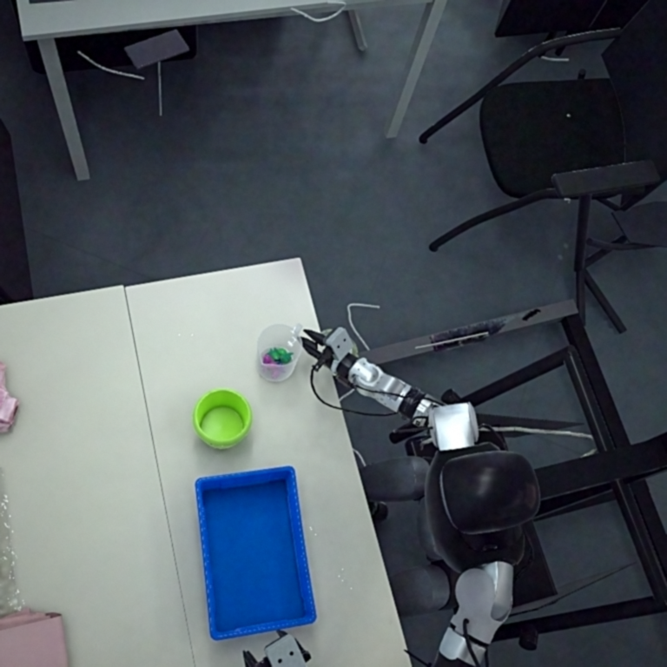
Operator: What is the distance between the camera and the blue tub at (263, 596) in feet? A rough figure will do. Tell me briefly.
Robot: 5 ft.
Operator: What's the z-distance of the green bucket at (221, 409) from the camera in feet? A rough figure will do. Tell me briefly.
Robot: Close to 5 ft.
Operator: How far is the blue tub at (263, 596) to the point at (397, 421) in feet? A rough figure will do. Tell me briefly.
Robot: Close to 3 ft.
